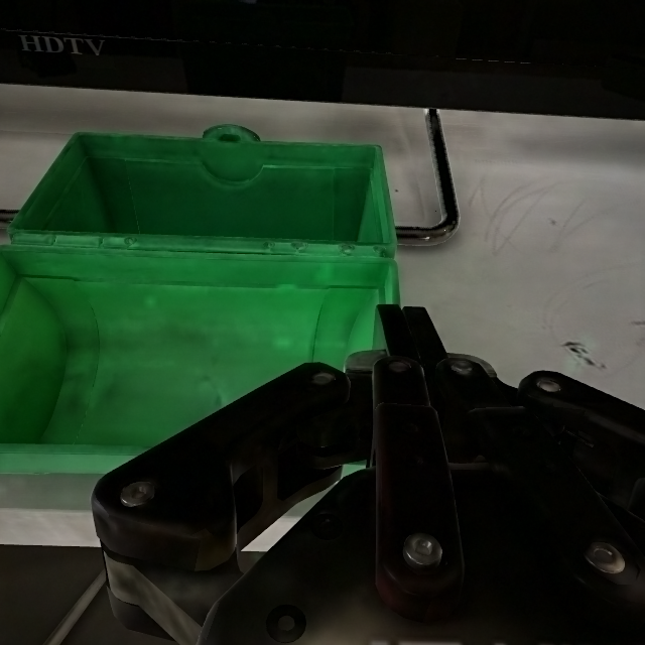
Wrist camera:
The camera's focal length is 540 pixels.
Which sits in front relative to the camera, the spot at (379, 445) or the spot at (293, 597)?
=> the spot at (293, 597)
Distance from camera to the spot at (255, 135) minus distance to the spot at (290, 294): what is it?
=> around 4.5 centimetres
distance from the spot at (255, 135) to the spot at (379, 445)?
=> around 18.7 centimetres
Camera-wise, the spot at (153, 376) or the spot at (459, 200), which is closer?
=> the spot at (153, 376)
If I drew a straight line from the spot at (153, 376) to the spot at (233, 137), how long would it be?
=> around 11.5 centimetres
Looking at this photo, what's the depth of the spot at (233, 137)?
=> around 24.3 centimetres
